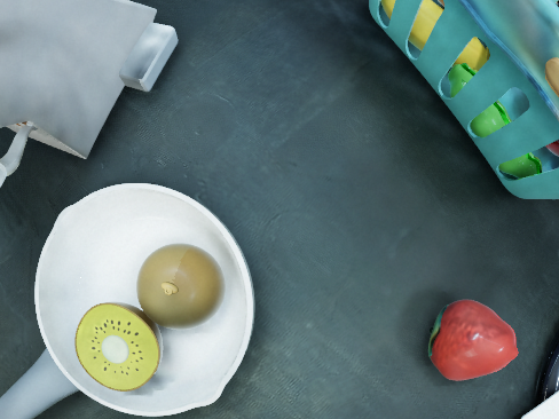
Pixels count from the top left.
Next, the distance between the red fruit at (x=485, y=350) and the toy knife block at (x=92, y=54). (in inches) 9.9 in
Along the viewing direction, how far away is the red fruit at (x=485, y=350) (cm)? 14.5 cm
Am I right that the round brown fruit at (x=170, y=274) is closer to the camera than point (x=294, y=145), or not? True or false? True
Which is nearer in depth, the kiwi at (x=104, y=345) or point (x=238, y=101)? The kiwi at (x=104, y=345)
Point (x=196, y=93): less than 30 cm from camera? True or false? True
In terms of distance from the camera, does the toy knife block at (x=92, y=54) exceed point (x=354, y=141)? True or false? False
